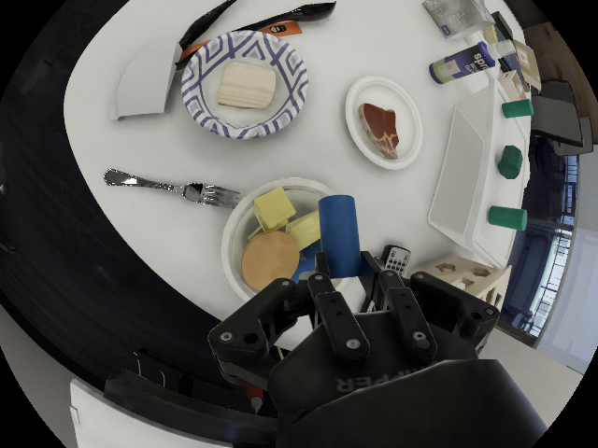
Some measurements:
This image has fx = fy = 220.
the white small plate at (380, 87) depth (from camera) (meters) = 0.29
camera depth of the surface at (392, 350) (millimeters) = 67
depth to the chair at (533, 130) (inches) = 24
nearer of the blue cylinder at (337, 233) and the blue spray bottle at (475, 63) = blue cylinder
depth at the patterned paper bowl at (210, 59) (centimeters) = 20
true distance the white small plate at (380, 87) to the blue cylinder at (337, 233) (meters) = 0.28
